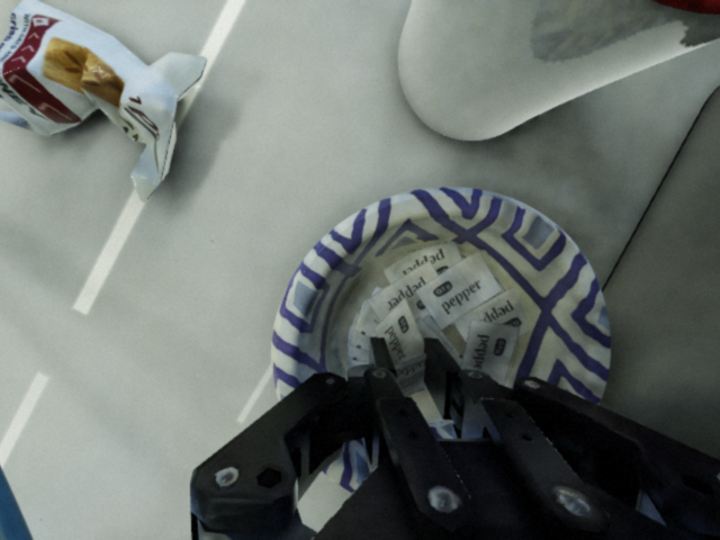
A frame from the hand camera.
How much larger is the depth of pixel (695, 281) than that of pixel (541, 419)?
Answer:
The extra depth of pixel (695, 281) over pixel (541, 419) is 2.6 centimeters.
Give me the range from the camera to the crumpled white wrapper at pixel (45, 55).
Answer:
In this image, the depth of the crumpled white wrapper at pixel (45, 55) is roughly 12.5 centimeters.
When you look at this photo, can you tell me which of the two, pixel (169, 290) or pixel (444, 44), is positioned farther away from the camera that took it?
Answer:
Between pixel (444, 44) and pixel (169, 290), the one that lies farther from the camera is pixel (169, 290).
